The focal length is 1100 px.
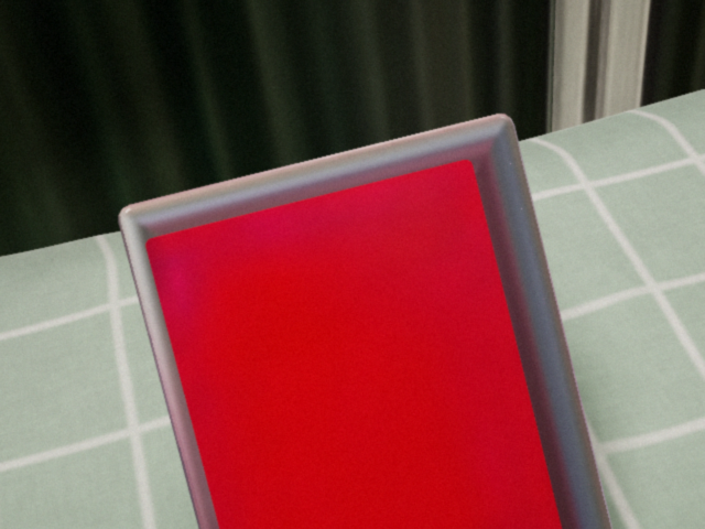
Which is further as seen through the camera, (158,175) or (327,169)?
(158,175)

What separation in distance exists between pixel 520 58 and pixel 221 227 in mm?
512

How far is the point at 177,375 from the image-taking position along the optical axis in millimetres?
226

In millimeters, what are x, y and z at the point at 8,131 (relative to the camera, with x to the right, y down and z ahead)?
(-140, -54, 446)

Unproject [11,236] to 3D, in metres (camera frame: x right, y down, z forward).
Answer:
(-0.146, -0.012, 0.471)

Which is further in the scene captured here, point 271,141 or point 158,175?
point 271,141

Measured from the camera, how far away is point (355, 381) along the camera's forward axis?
22.9cm

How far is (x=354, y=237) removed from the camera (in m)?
0.229

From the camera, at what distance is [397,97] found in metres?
0.627

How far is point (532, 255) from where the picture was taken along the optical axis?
233mm

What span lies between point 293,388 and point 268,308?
1.8 cm

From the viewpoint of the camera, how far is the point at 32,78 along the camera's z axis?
443 mm

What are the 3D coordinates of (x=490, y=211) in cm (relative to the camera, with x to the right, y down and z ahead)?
(2.9, -1.1, 23.2)

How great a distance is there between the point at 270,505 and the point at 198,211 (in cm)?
6.3

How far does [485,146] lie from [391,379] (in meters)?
0.053

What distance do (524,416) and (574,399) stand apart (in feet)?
0.037

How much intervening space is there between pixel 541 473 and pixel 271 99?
351 millimetres

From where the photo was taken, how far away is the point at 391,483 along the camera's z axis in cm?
23.1

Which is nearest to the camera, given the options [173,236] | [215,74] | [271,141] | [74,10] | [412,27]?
[173,236]

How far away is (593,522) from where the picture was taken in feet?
0.775

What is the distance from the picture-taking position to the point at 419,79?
634mm

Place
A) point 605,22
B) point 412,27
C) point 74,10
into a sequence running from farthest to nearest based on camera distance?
point 605,22
point 412,27
point 74,10

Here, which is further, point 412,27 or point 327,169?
point 412,27
